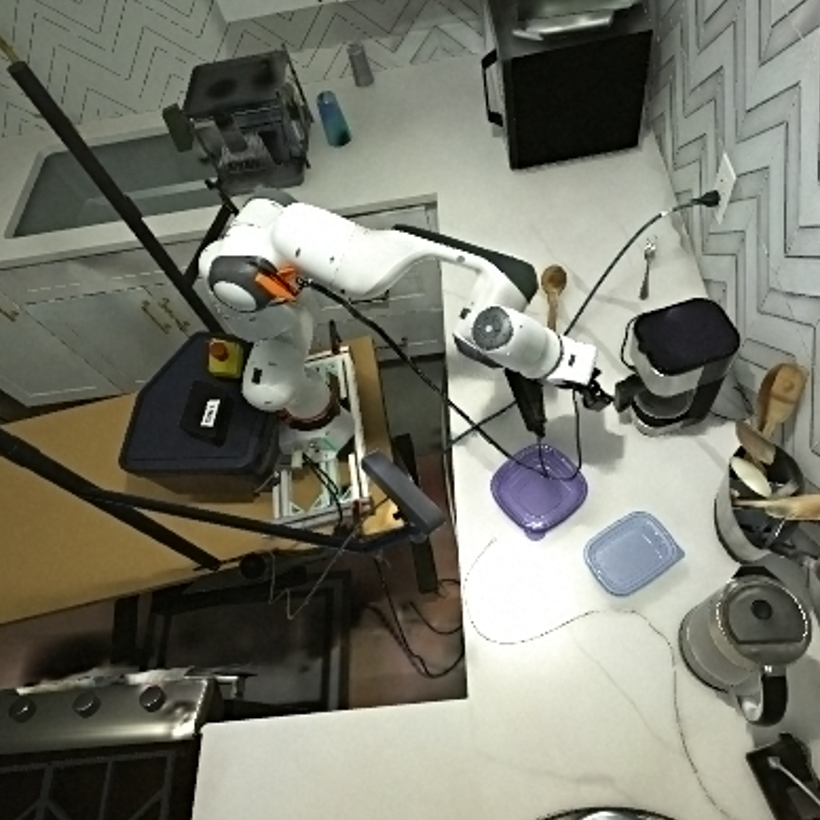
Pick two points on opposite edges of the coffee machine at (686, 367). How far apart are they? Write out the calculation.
Real span ≈ 16.1 cm
Opposite edges: (636, 367), (728, 367)
Span in the image = 728 - 636 = 92 px
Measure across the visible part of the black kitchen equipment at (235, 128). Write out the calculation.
Real span ≈ 42.9 cm
Opposite edges: (175, 144), (308, 110)
Span in the image = √((308 - 175)² + (144 - 110)²) = 137 px
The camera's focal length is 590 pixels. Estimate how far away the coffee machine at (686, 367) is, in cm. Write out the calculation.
Distance = focal length × real span / span in the image = 590 × 16.1 / 92 = 103.2 cm
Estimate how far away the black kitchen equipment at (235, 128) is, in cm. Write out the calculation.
Distance = focal length × real span / span in the image = 590 × 42.9 / 137 = 184.8 cm
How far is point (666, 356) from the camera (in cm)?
105.6
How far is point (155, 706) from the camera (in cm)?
113.7
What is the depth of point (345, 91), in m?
1.989
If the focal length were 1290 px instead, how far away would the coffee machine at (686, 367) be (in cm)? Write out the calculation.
Distance = focal length × real span / span in the image = 1290 × 16.1 / 92 = 225.8 cm
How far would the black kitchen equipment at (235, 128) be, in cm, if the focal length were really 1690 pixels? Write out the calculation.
Distance = focal length × real span / span in the image = 1690 × 42.9 / 137 = 529.2 cm
